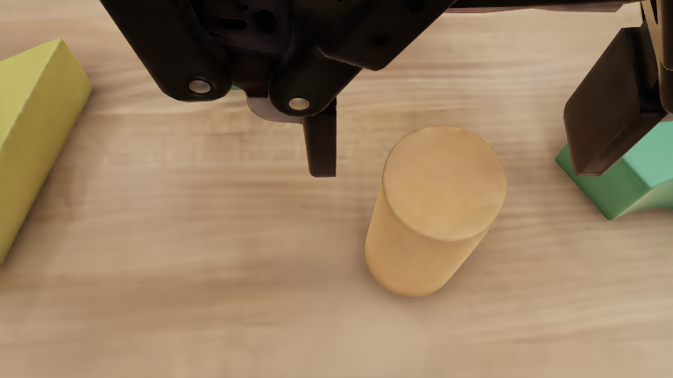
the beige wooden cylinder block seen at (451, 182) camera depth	0.182 m
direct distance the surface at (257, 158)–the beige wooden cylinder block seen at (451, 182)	0.113 m
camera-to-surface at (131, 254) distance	0.253 m
